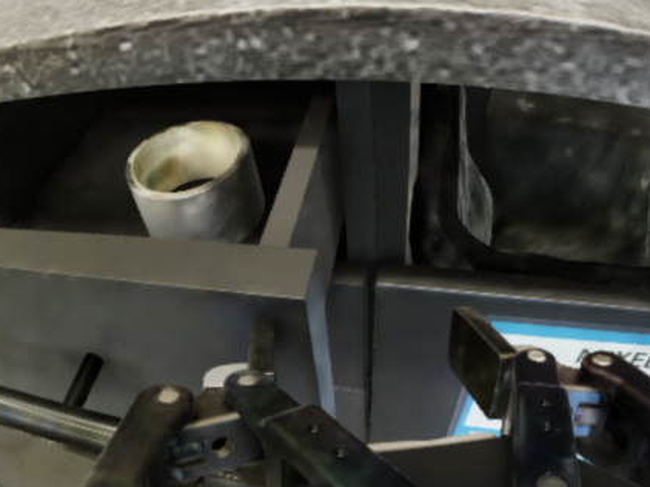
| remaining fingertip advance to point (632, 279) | 13.0 centimeters. |
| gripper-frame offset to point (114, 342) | 9.3 centimeters to the left, then 1.6 centimeters down, then 2.9 centimeters forward. |
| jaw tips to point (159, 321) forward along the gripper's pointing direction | 1.1 centimeters. |
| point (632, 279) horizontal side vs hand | Right. |
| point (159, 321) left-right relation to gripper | Left. |
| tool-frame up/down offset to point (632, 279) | 2.9 centimeters down. |
